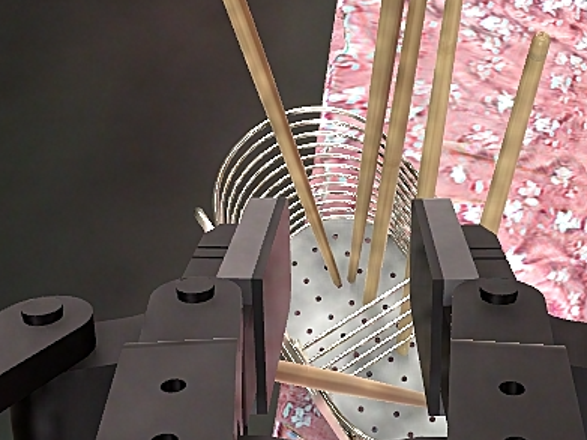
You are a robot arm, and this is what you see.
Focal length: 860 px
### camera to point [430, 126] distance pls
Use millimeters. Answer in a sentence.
From the lens, point [430, 126] is about 291mm away.

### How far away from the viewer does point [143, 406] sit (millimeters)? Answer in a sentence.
From where the picture was taken, point [143, 406] is about 82mm away.

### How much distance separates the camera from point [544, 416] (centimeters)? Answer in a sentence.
Looking through the camera, point [544, 416] is about 7.8cm away.

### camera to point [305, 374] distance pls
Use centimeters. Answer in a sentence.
Measured from the camera, point [305, 374] is 25.6cm away.

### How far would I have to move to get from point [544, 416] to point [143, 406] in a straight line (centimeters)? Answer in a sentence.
The distance of point [544, 416] from point [143, 406] is about 3.7cm.

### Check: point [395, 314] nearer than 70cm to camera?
yes

